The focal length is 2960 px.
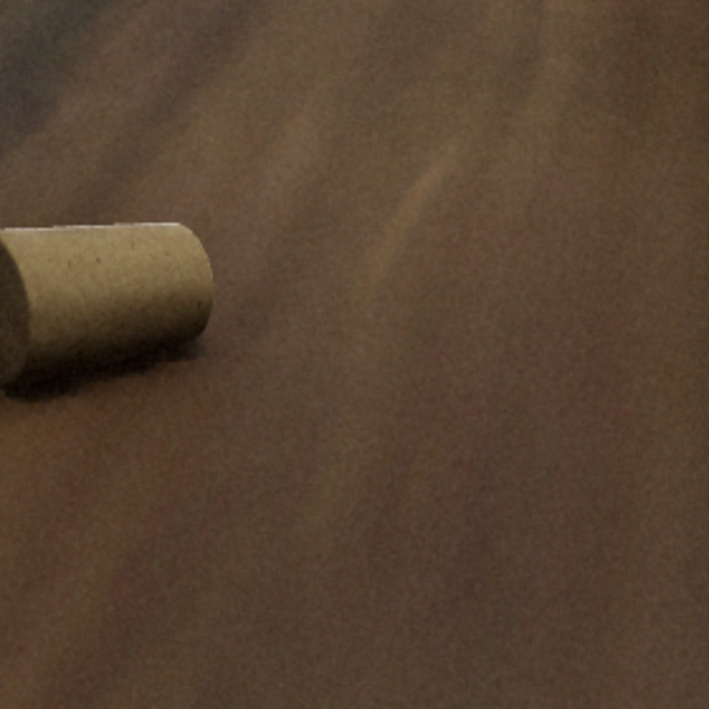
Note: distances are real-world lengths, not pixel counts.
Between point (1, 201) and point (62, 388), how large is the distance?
78 millimetres

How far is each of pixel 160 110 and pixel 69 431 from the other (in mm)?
140

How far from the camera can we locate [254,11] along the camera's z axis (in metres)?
0.57

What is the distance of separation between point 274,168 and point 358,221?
2.9cm

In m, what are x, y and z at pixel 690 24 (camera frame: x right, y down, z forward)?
(0.063, -0.063, 0.563)

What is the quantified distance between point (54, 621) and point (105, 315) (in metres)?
0.07

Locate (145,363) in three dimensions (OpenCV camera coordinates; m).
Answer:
(-0.028, 0.001, 0.399)

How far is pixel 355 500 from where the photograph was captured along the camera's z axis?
359 millimetres

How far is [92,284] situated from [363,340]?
0.04m

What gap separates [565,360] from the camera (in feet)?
1.32

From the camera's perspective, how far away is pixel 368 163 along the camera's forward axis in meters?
0.48

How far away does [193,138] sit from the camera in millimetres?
493

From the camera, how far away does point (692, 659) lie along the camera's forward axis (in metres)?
0.32

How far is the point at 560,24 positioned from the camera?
1.844 feet

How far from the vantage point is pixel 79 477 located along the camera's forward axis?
14.33 inches

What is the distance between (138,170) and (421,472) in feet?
0.41

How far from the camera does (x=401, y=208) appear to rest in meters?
0.46

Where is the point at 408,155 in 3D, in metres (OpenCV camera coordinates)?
(0.009, -0.033, 0.485)
